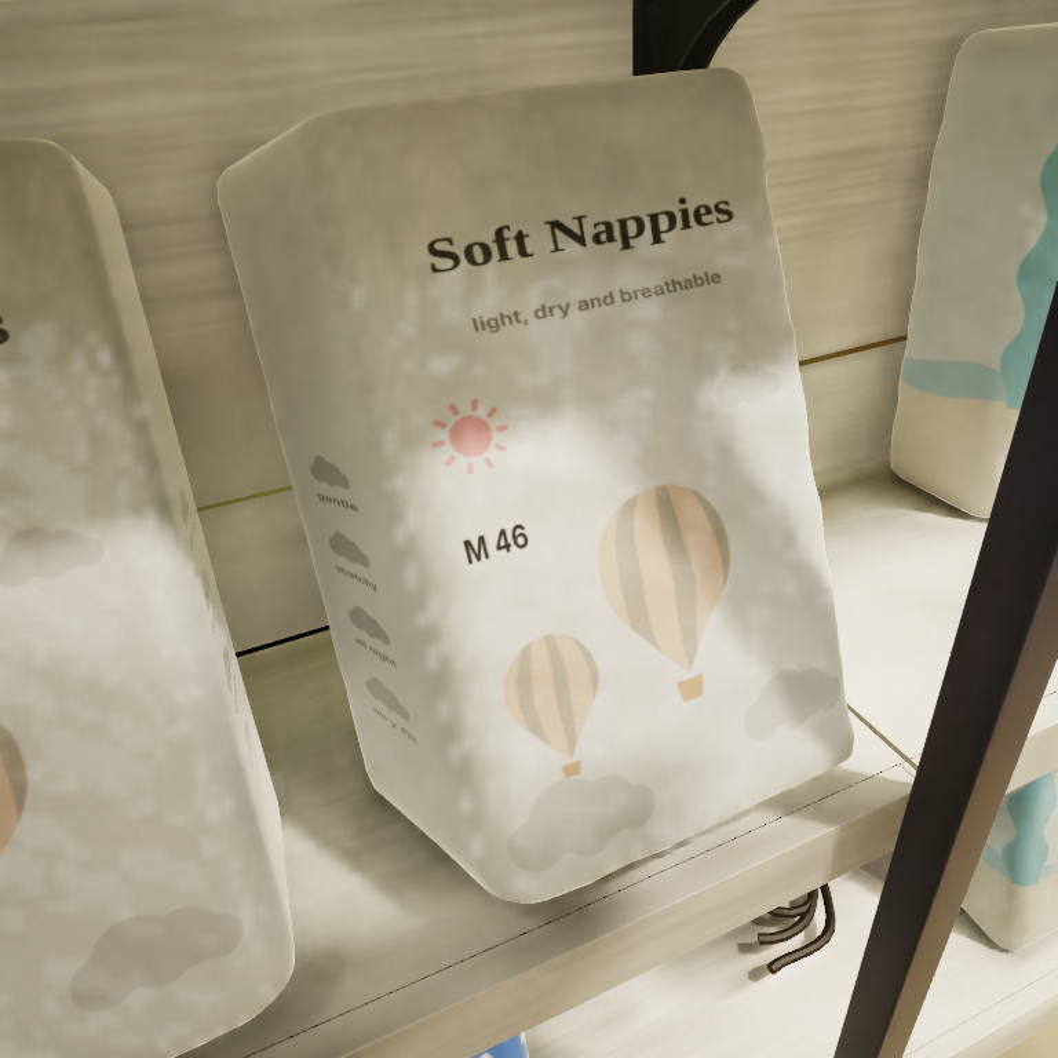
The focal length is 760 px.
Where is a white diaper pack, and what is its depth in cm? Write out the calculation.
Pixel: (617, 521)
Edge pixels: (471, 93), (665, 848)
Apparent size = sqrt((665 - 471)^2 + (848 - 93)^2) = 780 px
True size: about 34.2 cm
Depth = focal length * true size / apparent size = 760 * 34.2 / 780 = 33.3 cm
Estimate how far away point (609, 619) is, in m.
0.342
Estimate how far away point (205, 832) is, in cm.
29.6
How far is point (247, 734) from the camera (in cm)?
36.8
